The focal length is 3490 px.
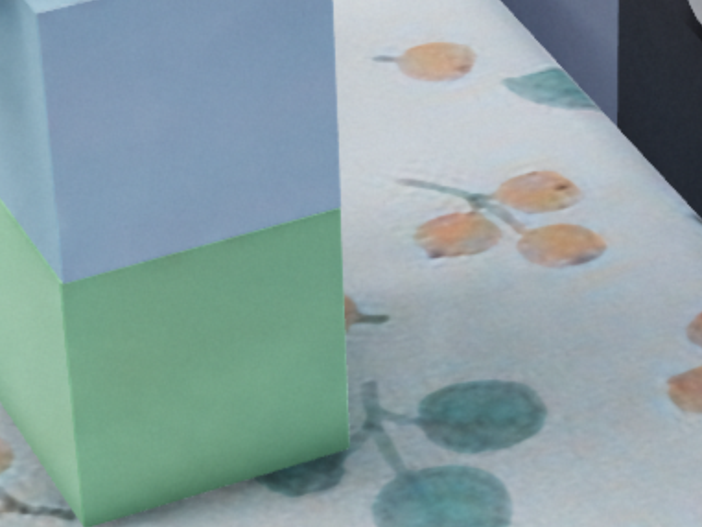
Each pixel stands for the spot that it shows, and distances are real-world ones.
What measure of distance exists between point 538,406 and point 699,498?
0.05 meters

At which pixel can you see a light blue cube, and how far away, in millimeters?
[72, 72], 759 millimeters

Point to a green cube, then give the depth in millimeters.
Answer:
(227, 327), 813 millimeters

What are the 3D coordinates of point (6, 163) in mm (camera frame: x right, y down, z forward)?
(-79, -23, 803)

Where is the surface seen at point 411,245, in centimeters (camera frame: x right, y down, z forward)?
(1.6, -0.5, 92.4)

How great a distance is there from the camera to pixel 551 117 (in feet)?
3.21

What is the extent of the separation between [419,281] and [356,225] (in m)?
0.03

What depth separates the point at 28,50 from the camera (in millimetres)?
760

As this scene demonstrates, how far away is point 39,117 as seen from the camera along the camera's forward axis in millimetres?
766

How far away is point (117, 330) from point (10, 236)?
0.125 ft

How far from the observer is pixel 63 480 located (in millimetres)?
830

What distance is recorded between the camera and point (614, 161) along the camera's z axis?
95.7cm

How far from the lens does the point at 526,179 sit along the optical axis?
0.95 m

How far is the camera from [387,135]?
0.97m

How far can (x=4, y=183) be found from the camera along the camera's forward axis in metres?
0.81

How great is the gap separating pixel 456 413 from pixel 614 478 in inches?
1.85
